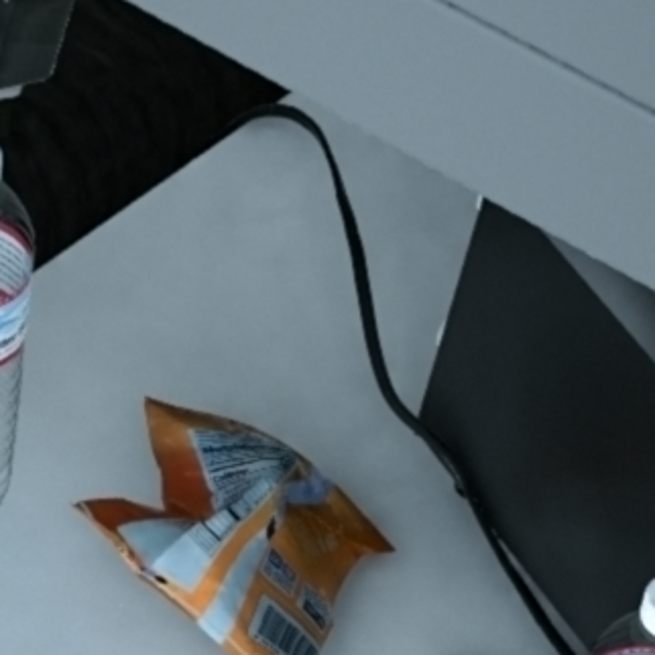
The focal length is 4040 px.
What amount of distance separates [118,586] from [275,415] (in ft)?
0.468

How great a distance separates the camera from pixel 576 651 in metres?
1.798

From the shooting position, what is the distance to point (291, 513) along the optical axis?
1.779 metres

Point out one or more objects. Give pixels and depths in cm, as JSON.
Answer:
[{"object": "black power cord", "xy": [383, 373], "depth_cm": 186.2}, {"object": "orange snack bag", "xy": [259, 507], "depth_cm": 175.1}]

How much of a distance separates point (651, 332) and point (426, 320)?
0.319 metres

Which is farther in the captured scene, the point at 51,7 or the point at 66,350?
the point at 66,350

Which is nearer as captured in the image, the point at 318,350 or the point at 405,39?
the point at 405,39

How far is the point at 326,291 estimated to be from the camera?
1971 millimetres

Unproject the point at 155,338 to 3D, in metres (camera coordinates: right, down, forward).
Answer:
(-0.082, 0.005, 1.929)

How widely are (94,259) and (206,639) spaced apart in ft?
0.869

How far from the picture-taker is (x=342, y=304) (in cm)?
196.6

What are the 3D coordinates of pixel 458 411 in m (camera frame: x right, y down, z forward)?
(0.059, 0.038, 1.818)

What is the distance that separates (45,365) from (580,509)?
0.300m

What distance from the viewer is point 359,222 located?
2.016 metres

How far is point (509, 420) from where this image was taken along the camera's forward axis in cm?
177.7

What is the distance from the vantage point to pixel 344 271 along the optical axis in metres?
1.985

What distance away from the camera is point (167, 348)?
1.925 metres

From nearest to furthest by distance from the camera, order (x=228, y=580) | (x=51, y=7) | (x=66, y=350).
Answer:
(x=51, y=7) → (x=228, y=580) → (x=66, y=350)
